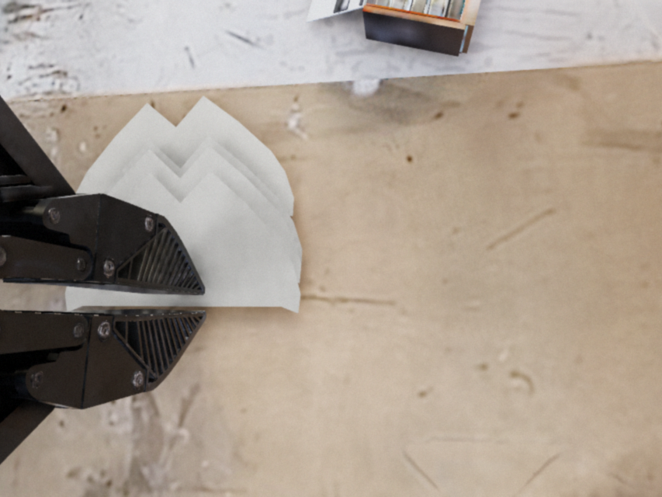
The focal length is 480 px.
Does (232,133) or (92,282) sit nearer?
(92,282)

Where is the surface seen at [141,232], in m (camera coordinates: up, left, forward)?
(0.005, 0.059, 0.150)

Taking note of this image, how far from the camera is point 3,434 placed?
107 millimetres

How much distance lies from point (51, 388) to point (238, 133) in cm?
13.5

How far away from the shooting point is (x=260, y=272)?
202mm

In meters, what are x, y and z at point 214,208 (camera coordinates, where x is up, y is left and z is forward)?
(0.017, 0.050, 0.205)

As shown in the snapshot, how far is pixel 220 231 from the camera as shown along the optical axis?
20.5 centimetres

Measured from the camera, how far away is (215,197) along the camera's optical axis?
20.5 centimetres

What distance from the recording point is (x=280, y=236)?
0.203 metres

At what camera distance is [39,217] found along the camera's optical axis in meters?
0.110

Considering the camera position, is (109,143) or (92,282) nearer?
(92,282)

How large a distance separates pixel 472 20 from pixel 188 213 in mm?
141

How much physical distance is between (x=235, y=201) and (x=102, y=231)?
7.8 centimetres

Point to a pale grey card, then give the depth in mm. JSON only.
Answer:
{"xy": [200, 151], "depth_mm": 211}

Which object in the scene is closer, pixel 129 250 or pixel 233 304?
pixel 129 250

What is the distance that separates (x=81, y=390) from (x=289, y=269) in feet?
0.307

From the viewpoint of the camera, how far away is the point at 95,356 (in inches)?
5.04

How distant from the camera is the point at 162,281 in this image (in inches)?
6.48
